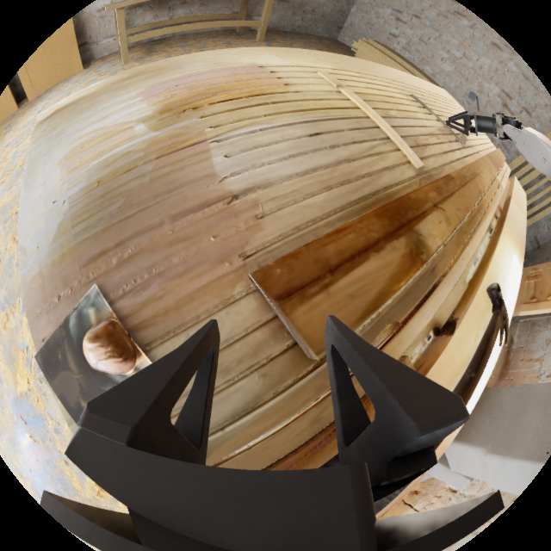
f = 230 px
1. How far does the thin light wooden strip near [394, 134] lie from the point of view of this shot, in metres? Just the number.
0.333
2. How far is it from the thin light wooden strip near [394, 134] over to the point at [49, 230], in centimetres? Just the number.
55.6
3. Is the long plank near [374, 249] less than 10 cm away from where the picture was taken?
no
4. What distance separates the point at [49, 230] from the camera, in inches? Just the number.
6.3
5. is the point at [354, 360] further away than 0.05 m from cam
yes
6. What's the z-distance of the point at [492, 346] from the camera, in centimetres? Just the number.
22.6
